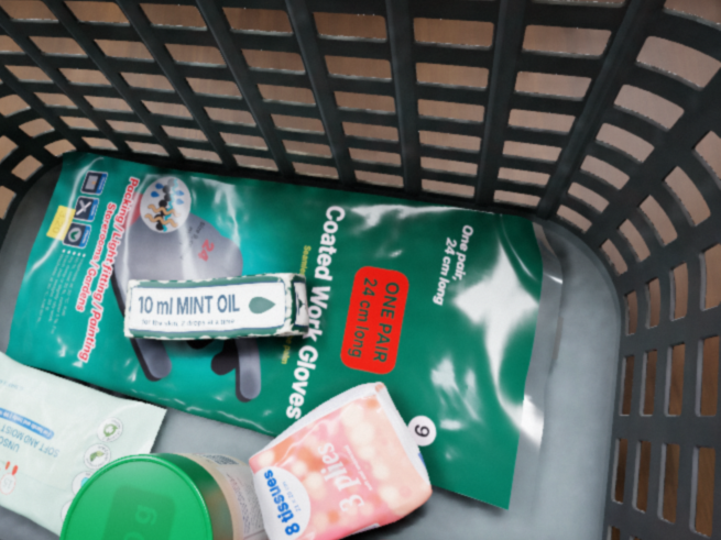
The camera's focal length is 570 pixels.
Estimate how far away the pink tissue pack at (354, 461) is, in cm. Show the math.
Physical span ≈ 7.8 cm
Edges: (258, 500), (413, 438)
Apparent span = √((413 − 258)² + (500 − 438)²) = 167 px
Depth = focal length × physical span / apparent span = 570 × 7.8 / 167 = 26.6 cm
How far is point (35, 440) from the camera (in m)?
0.311
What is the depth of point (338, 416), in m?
0.268
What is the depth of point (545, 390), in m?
0.281
